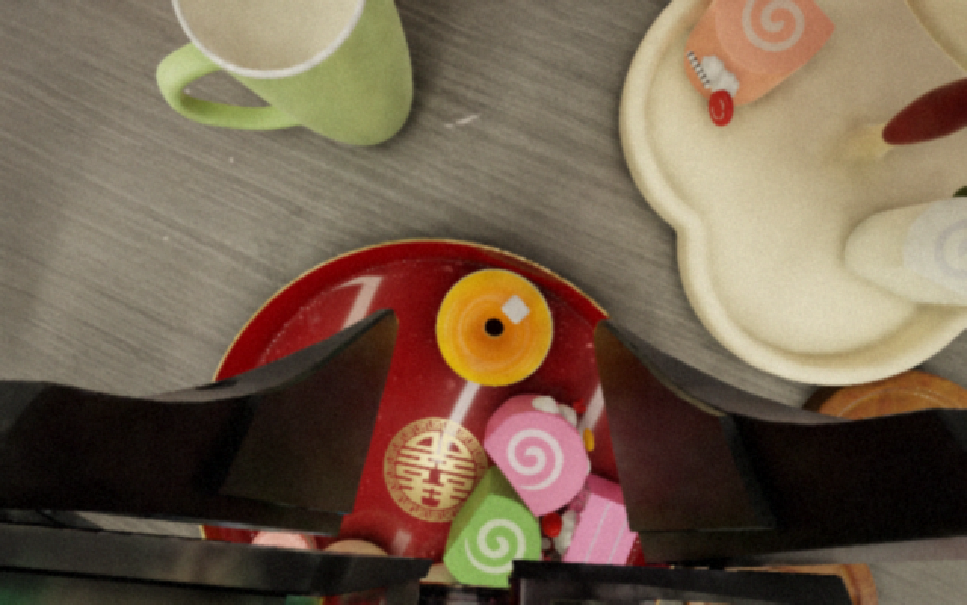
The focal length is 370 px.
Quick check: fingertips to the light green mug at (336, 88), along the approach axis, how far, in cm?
8.6

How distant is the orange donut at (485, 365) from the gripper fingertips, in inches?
2.8

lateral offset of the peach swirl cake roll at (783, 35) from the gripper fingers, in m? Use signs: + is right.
0.141

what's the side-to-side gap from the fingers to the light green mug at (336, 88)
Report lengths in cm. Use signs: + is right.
-7.3

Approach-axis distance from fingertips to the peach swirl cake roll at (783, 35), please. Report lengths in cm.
14.7

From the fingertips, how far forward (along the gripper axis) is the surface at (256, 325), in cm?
3.5

